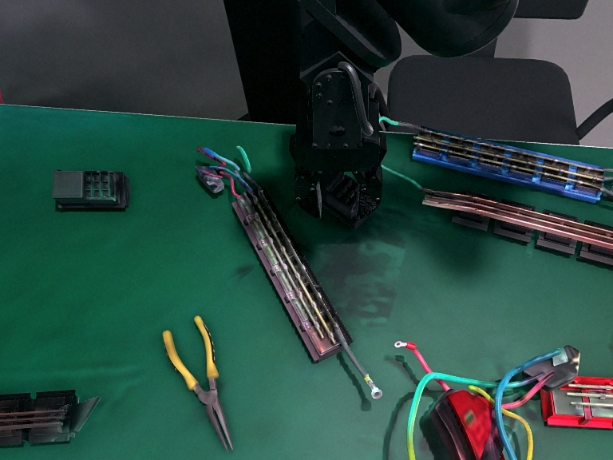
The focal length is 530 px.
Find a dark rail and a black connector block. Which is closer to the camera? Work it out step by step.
Dark rail: pixel (330, 332), depth: about 60.8 cm
Black connector block: pixel (76, 184), depth: about 71.2 cm
Comparison: 60.8 < 71.2
Answer: dark rail
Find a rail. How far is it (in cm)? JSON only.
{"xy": [508, 214], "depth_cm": 67.5}
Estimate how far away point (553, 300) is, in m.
0.650
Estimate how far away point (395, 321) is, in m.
0.649
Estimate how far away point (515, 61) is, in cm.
122.3
